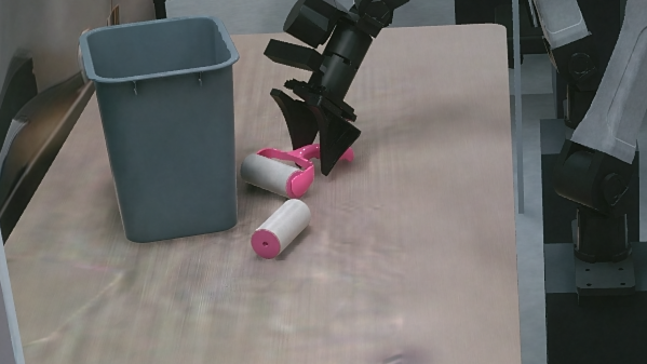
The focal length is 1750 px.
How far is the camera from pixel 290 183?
2.419 metres

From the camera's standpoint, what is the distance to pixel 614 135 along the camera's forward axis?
208.2cm

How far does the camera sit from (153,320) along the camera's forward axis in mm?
2128

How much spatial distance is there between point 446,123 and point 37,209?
0.635 metres

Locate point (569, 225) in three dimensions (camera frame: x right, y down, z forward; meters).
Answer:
(0.362, 0.063, 2.568)

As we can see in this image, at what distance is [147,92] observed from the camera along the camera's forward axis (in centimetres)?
224.2

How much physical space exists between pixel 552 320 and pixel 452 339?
17.1 cm

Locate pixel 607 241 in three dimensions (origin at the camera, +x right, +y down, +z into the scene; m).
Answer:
(0.346, 0.072, 2.131)

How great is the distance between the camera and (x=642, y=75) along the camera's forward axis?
209.0 centimetres

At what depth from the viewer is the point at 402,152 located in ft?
8.423

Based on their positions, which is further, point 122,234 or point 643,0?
point 122,234

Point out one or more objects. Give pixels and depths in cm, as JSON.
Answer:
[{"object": "pink lint roller handle", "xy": [299, 186], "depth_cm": 242.4}, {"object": "grey trash bin", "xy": [166, 124], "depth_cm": 226.6}, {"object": "white lint roller refill", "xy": [271, 241], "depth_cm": 225.0}]

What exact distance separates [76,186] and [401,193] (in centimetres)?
48.2

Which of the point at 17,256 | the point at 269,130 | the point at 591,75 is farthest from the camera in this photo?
the point at 269,130

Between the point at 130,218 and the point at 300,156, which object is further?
the point at 300,156

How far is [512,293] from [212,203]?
0.443 m

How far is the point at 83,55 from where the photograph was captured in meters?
2.322

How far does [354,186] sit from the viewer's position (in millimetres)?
2465
